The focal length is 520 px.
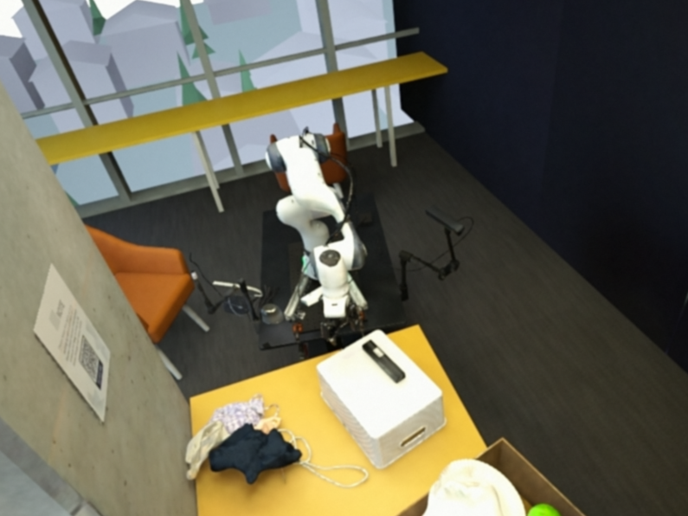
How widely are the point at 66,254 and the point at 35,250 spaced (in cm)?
15.2

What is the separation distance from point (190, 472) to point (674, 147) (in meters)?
2.31

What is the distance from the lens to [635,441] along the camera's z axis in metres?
2.30

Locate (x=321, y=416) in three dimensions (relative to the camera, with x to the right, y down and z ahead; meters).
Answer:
(-0.076, 0.552, 1.800)

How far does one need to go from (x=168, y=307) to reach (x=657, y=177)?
2.52m

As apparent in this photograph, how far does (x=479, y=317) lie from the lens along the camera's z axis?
9.937ft

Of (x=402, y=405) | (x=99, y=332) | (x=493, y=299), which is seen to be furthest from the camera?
(x=493, y=299)

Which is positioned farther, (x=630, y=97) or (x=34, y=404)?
(x=630, y=97)

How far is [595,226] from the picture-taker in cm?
289.6

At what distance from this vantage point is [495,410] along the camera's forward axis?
2532mm

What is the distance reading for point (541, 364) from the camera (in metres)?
2.70

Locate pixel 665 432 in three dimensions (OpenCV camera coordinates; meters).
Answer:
(1.490, 0.806, 2.306)

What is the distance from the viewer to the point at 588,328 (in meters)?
2.84

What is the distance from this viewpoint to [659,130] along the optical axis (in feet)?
7.47

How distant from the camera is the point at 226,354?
310.0 centimetres

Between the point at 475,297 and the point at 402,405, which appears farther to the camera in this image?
the point at 475,297

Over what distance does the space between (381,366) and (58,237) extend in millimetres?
998
